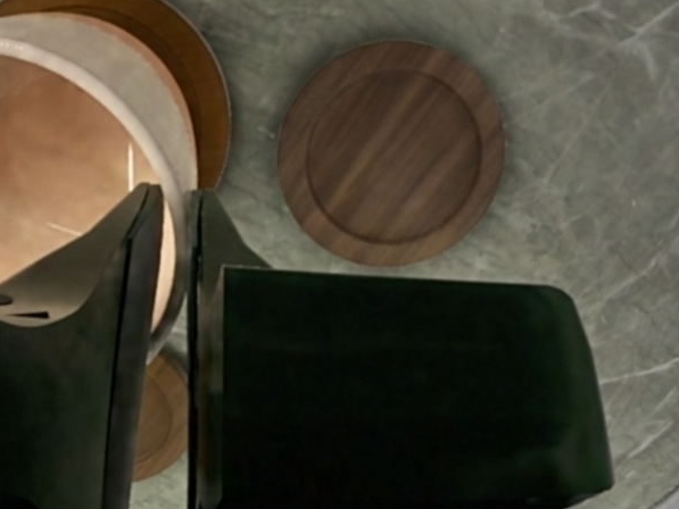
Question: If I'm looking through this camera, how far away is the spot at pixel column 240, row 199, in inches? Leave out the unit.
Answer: 10.4

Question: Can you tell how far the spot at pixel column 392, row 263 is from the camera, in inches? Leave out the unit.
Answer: 10.8

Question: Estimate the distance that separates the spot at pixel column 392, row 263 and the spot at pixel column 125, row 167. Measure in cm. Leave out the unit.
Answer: 11.7

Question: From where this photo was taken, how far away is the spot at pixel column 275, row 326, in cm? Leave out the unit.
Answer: 3.5

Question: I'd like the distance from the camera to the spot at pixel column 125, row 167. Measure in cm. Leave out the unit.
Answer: 20.5

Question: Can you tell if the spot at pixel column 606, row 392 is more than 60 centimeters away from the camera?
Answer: no

